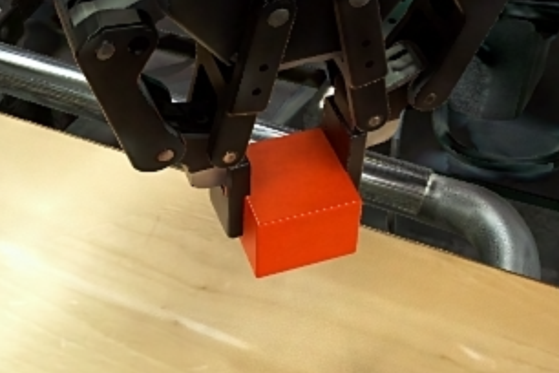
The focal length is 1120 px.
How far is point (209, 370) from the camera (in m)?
0.414
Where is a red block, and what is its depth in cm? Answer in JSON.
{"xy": [296, 203], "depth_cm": 35.9}
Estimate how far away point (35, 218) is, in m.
0.462
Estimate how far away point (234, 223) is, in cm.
36.9
